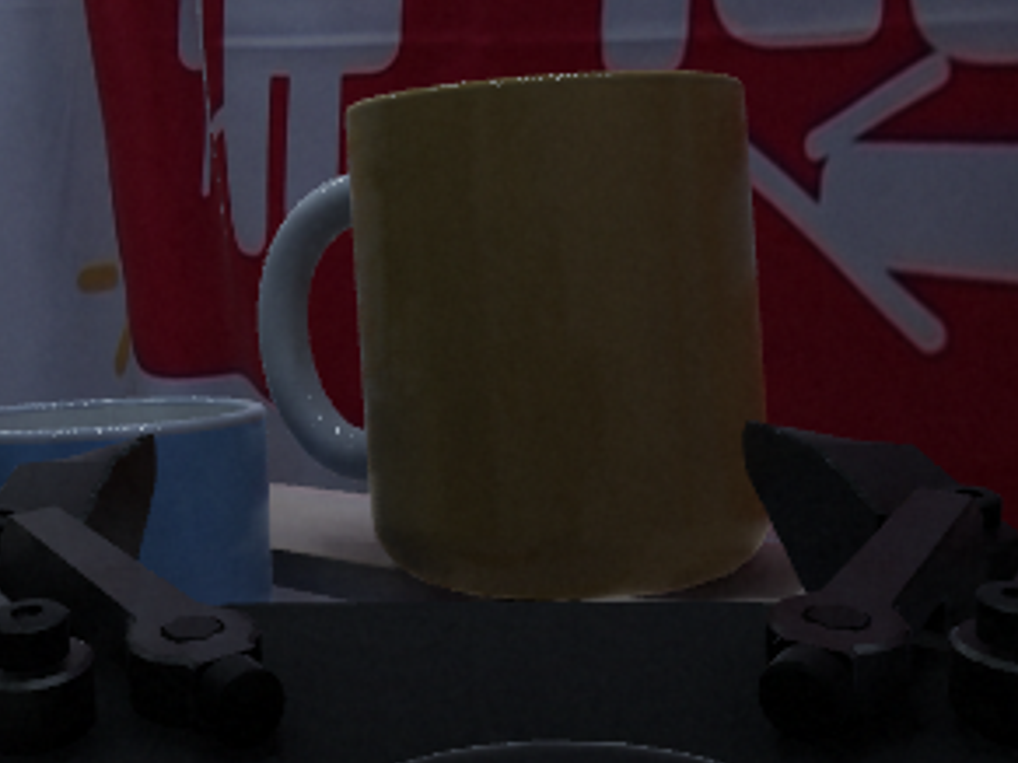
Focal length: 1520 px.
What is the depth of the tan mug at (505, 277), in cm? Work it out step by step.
True size ≈ 9.8 cm
Opposite edges: (493, 81), (527, 598)
Size in pixels = sqrt((527 - 493)^2 + (598 - 81)^2) = 518 px
Depth = focal length * true size / size in pixels = 1520 * 9.8 / 518 = 28.8 cm
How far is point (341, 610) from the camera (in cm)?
14.2
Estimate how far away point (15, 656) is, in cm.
11.7
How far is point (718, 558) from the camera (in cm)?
29.1
